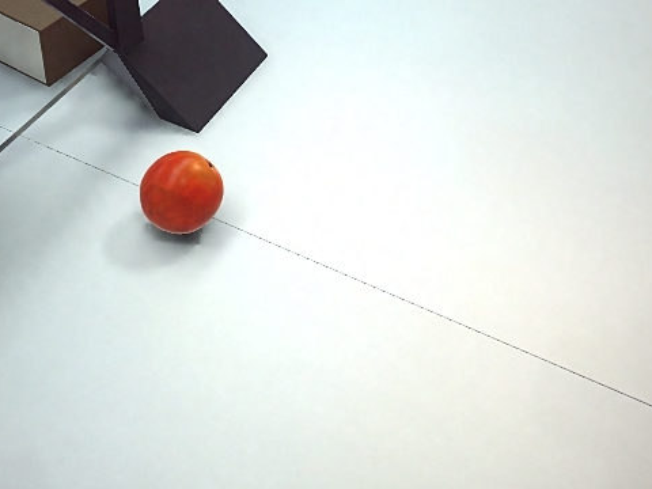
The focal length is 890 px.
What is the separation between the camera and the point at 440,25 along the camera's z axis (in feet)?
3.605

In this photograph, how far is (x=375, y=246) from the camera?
84.1 centimetres

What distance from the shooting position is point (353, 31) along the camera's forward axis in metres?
1.069

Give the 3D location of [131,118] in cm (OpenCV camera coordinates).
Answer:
(-20.4, -13.1, 92.1)

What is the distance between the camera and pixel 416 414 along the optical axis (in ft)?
2.371

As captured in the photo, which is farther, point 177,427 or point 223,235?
point 223,235

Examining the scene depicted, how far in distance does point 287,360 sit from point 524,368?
0.675 ft

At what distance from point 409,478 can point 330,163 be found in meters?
0.352

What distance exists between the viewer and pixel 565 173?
941 mm

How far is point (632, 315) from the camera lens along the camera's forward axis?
0.820 metres

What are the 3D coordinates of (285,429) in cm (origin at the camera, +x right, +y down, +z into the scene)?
(-3.2, 14.7, 70.0)

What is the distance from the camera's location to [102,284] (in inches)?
30.47

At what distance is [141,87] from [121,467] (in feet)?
1.338

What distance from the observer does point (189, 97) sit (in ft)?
3.026

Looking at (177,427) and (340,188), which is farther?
(340,188)

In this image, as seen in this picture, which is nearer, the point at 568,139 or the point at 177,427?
the point at 177,427

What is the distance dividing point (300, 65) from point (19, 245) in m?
0.389
